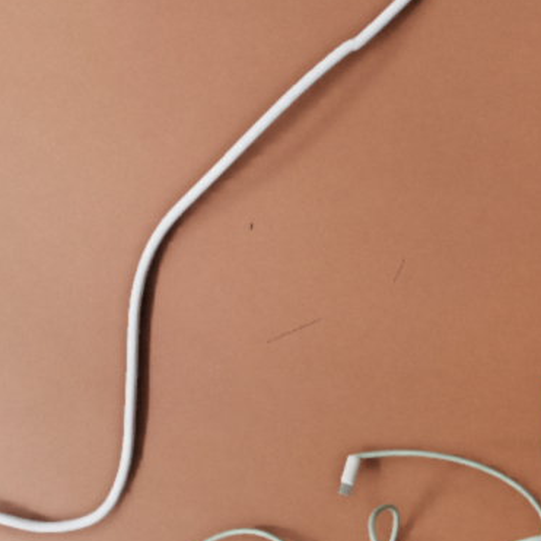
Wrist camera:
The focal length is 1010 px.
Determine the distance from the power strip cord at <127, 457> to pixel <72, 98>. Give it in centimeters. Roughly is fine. about 21 cm
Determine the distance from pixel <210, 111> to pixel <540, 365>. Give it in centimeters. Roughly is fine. about 24 cm
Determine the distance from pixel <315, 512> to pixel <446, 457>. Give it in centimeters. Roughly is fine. about 9 cm
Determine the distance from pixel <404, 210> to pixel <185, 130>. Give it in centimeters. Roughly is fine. about 14 cm
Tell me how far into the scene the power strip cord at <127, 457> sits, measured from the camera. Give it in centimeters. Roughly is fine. about 60 cm
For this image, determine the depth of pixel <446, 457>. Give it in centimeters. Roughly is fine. about 58 cm
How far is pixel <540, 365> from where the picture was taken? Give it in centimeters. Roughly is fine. about 57 cm
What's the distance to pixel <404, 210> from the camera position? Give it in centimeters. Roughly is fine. about 59 cm
